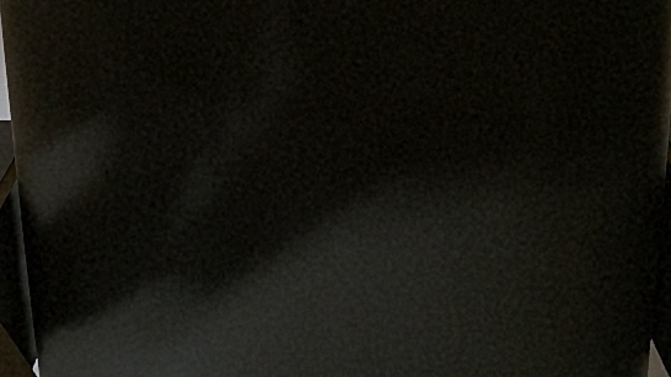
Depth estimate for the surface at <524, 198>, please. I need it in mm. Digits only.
123

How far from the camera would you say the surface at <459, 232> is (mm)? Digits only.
124

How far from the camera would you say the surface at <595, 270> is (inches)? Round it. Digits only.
5

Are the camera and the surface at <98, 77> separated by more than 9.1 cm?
Yes

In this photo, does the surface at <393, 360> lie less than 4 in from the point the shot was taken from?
No

